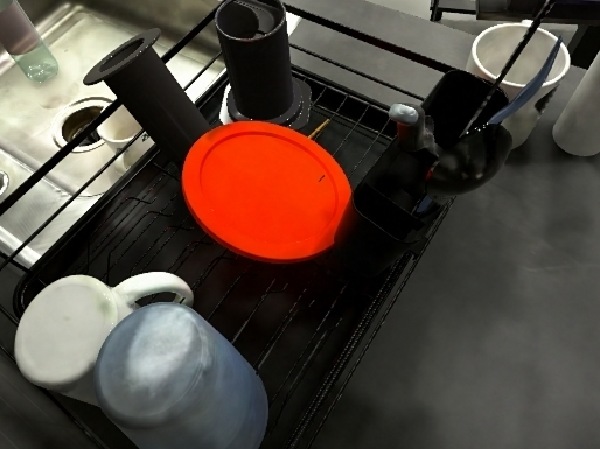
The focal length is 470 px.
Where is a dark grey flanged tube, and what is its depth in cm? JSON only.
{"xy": [181, 124], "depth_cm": 43.0}
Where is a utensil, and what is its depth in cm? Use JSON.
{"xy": [410, 116], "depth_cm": 30.2}
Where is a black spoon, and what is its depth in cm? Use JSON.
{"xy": [486, 148], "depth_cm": 23.3}
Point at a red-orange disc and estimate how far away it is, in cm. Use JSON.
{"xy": [285, 219], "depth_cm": 40.2}
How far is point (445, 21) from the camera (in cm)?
185.9
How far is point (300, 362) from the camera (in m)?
0.399
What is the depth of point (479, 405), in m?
0.383
